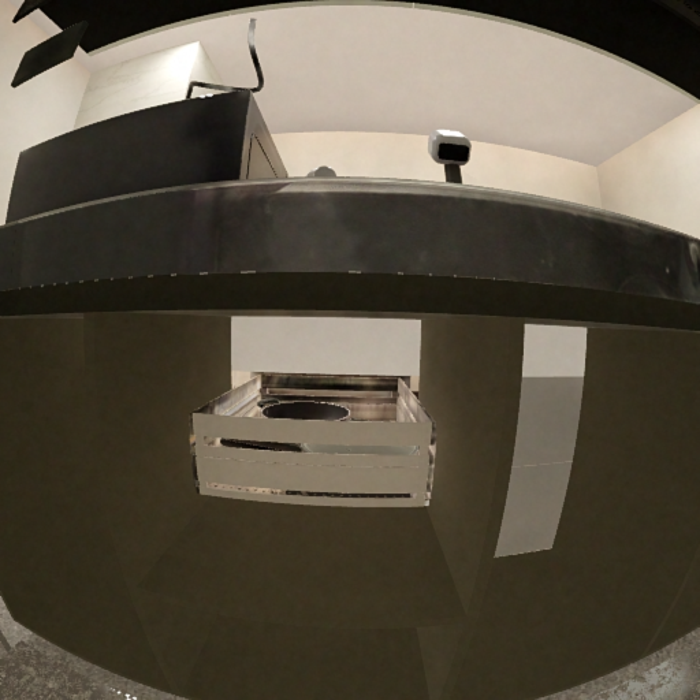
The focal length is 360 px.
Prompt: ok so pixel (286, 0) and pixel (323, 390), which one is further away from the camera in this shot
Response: Pixel (323, 390) is further away.

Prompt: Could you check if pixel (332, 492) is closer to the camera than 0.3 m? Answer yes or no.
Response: no

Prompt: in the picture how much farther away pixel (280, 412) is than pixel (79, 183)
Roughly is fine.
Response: 0.59 m.

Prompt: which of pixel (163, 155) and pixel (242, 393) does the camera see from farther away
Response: The farther one is pixel (242, 393).

